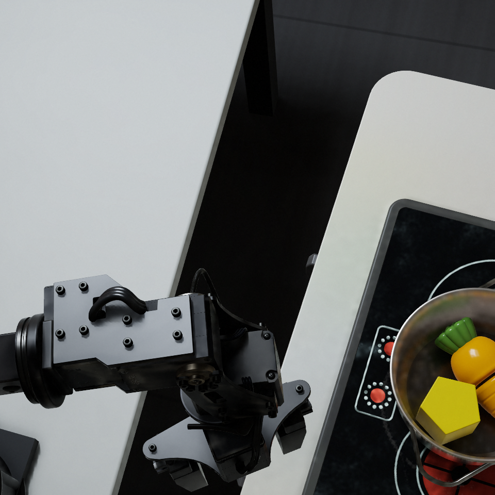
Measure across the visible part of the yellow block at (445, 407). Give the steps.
Physical size ≈ 4.0 cm
Edge pixels: (426, 396), (476, 426)
Apparent size = √((476 - 426)² + (426 - 396)²) = 58 px
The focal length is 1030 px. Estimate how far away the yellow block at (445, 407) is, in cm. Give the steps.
Depth = focal length · physical size / apparent size = 1030 · 4.0 / 58 = 71.0 cm
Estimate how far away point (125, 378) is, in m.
0.495
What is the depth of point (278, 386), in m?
0.520
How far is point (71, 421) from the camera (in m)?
0.902
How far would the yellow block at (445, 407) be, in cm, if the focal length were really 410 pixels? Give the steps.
Depth = focal length · physical size / apparent size = 410 · 4.0 / 58 = 28.3 cm
